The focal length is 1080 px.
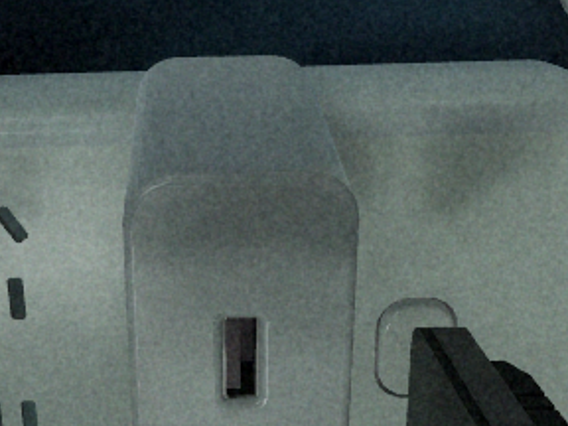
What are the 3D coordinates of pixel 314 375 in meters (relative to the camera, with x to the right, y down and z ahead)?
(0.004, 0.021, 0.137)

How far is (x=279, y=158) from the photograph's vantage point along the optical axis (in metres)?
0.129

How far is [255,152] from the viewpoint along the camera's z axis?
0.131 m

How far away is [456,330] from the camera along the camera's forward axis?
149 millimetres

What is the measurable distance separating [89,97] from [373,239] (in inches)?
2.13

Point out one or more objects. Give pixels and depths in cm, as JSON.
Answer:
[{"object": "white plug", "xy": [277, 192], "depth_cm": 12.6}]

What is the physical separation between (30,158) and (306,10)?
0.193 ft

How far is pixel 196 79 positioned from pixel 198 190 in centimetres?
3.7

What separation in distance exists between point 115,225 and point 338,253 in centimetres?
6.2

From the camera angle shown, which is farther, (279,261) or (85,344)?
(85,344)

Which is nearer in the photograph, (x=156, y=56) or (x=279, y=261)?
(x=279, y=261)

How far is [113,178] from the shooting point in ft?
0.582

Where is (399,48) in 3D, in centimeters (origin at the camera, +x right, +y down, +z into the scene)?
(2.1, -3.1, 20.3)

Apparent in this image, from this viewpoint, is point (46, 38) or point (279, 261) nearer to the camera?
point (279, 261)

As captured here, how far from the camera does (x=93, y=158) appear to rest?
176 mm

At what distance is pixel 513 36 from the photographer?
20.4cm

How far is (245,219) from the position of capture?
0.127 meters

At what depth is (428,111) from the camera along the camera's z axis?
0.587ft
